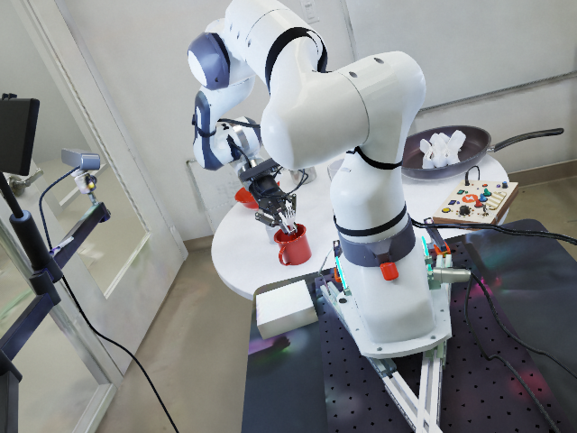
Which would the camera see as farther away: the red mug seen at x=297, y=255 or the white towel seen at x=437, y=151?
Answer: The white towel.
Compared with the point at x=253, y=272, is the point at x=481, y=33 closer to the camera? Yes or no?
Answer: No.
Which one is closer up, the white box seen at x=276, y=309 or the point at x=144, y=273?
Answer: The white box seen at x=276, y=309.
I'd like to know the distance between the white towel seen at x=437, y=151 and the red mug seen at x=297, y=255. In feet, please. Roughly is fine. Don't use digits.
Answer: Two feet.
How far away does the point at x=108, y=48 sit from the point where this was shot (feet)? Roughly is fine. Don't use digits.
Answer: Eight feet.
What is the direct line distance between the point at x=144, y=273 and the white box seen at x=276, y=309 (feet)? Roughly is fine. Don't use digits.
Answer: Six feet.
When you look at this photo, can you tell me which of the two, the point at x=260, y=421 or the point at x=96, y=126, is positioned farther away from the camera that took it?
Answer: The point at x=96, y=126.
